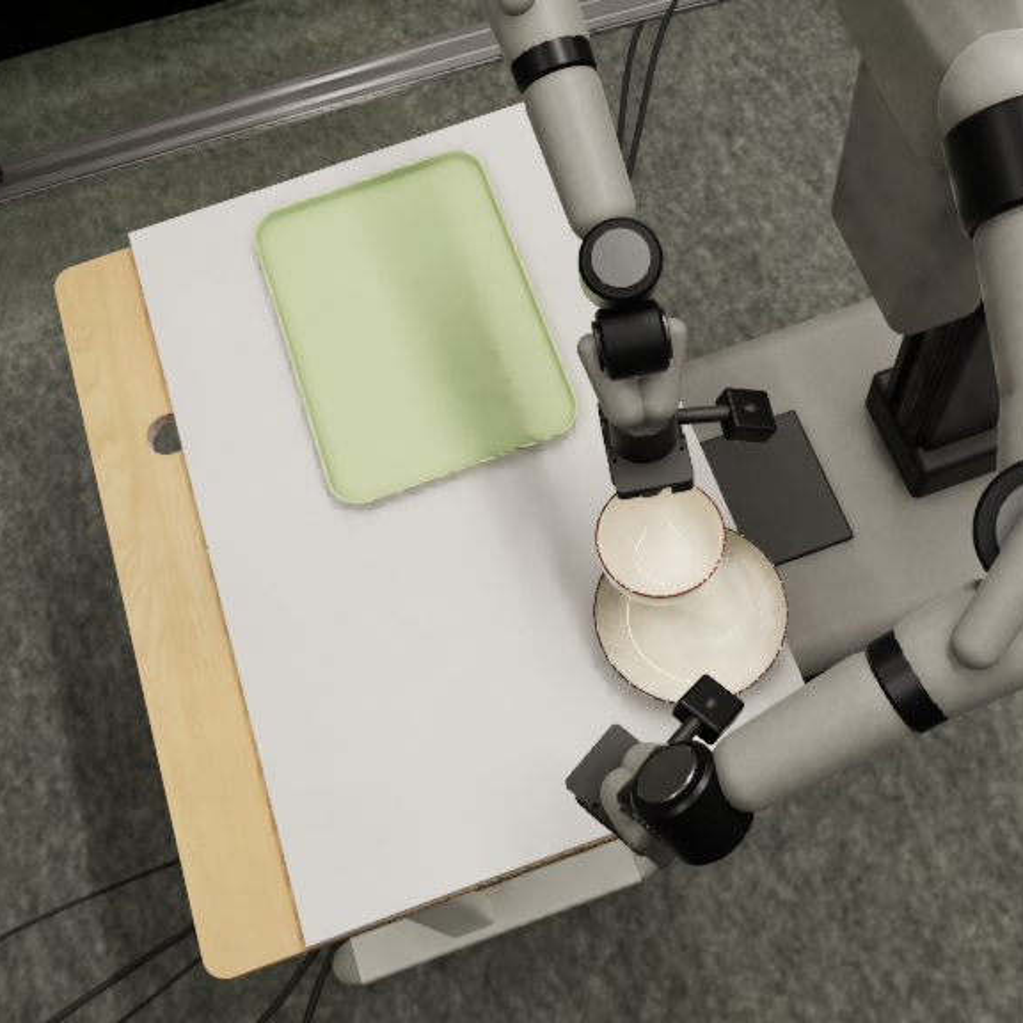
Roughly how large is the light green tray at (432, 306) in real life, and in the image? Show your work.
True size ~ 26.9 cm
Opposite edges: (291, 365), (532, 284)
Size in pixels = sqrt((532 - 291)**2 + (365 - 284)**2) = 254 px
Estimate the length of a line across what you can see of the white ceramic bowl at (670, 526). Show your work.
True size ~ 11.5 cm
Opposite edges: (596, 555), (726, 538)
Size in pixels = sqrt((726 - 596)**2 + (555 - 538)**2) = 131 px
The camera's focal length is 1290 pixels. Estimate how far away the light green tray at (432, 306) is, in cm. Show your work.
Depth = focal length * true size / size in pixels = 1290 * 26.9 / 254 = 136.6 cm
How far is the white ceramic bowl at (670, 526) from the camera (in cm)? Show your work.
Depth = focal length * true size / size in pixels = 1290 * 11.5 / 131 = 113.2 cm
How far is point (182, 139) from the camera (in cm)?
222.8
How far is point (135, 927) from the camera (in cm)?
175.7
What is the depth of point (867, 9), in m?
0.947
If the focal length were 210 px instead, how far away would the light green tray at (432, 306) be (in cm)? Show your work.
Depth = focal length * true size / size in pixels = 210 * 26.9 / 254 = 22.2 cm
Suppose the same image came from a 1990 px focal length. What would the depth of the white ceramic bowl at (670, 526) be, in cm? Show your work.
Depth = focal length * true size / size in pixels = 1990 * 11.5 / 131 = 174.7 cm
